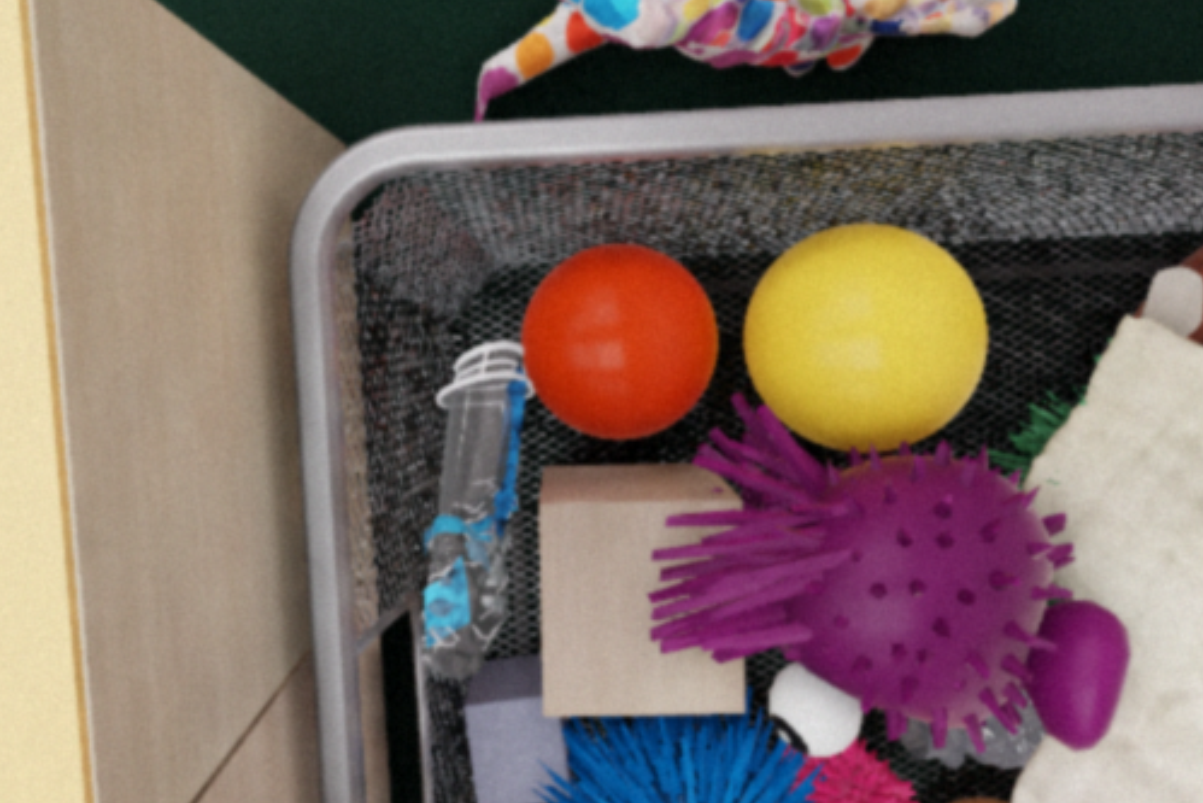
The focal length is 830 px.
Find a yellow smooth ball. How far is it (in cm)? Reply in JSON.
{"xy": [881, 326], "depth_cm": 19.0}
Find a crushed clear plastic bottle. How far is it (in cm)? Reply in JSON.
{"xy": [468, 473], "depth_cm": 20.5}
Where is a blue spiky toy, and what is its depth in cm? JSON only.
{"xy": [669, 799], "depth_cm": 20.5}
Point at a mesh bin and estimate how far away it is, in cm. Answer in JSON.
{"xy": [314, 456], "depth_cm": 17.6}
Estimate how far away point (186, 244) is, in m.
0.141
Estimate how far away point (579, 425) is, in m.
0.214
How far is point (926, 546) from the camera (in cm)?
17.5
